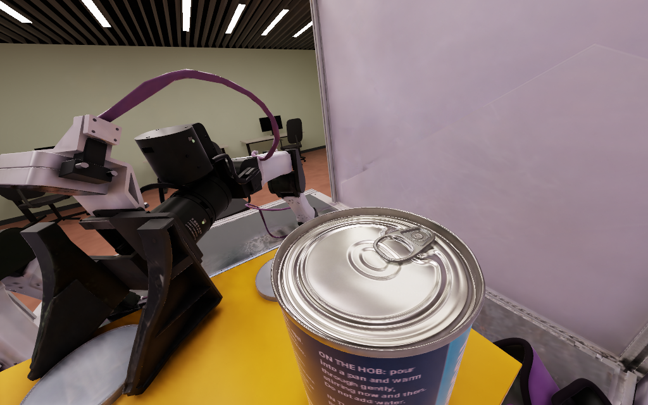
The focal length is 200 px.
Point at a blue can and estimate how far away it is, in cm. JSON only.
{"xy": [355, 330], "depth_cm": 6.5}
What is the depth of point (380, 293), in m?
0.078
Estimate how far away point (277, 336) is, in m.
0.174
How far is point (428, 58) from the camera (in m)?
0.563
